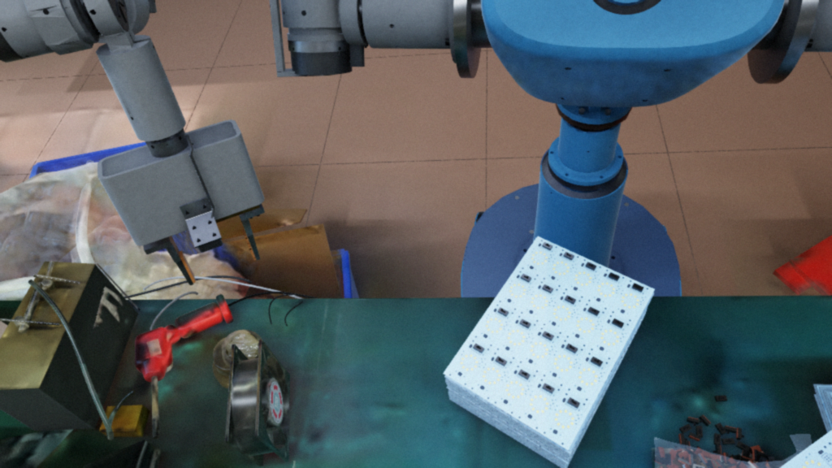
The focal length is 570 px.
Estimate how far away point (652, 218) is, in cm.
145.5
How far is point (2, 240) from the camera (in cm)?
135.7
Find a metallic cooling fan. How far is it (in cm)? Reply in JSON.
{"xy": [257, 413], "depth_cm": 66.7}
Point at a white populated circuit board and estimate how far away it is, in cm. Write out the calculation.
Position in the image: (559, 361)
Opposite edges: (494, 298), (611, 370)
Size in pixels = √((611 − 494)² + (370 − 298)²) = 137 px
Real size ≈ 16.7 cm
Distance = focal length × real size / size in pixels = 570 × 16.7 / 137 = 69.5 cm
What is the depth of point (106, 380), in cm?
83.2
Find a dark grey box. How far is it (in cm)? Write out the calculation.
Position in the image: (64, 355)
Opposite edges: (63, 429), (73, 262)
Size in pixels = √((73 − 63)² + (429 − 262)²) = 167 px
Real size ≈ 23.1 cm
Distance = focal length × real size / size in pixels = 570 × 23.1 / 167 = 78.8 cm
